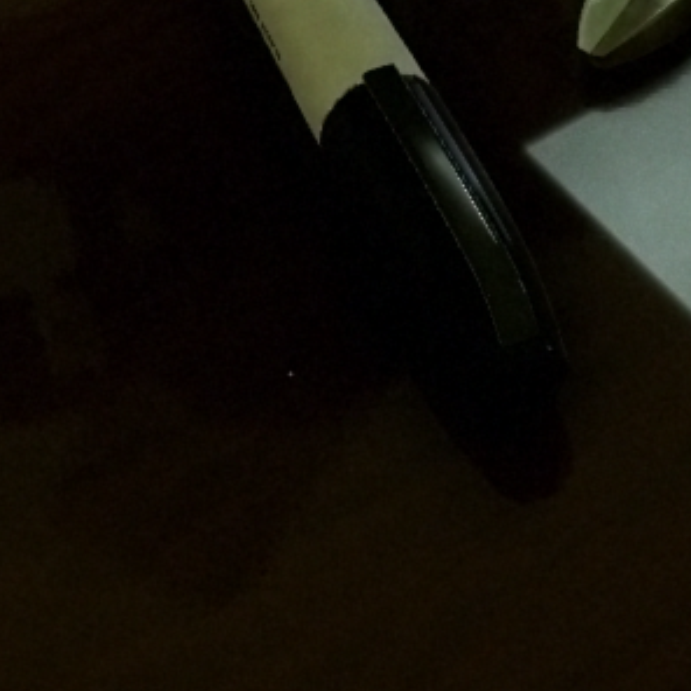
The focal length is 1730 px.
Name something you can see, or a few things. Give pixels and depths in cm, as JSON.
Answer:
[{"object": "white marker", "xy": [323, 17], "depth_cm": 24.7}]

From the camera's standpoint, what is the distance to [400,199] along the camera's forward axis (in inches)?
8.81

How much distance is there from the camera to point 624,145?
0.817ft

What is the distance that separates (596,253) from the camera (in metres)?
0.237

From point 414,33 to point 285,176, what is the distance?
35mm

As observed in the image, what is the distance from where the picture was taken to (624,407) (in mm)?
221

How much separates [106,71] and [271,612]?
103 mm

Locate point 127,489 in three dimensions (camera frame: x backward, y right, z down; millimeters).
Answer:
(-223, -28, 18)

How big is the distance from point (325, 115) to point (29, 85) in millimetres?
59

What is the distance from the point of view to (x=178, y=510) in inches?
8.68

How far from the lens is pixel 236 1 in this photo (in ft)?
0.918

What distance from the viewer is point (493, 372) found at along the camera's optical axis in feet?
0.687

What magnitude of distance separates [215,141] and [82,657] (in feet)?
0.280

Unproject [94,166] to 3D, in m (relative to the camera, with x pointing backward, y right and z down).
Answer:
(-0.260, -0.038, -0.027)

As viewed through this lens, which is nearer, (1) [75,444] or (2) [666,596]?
(2) [666,596]

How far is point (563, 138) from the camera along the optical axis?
0.824ft
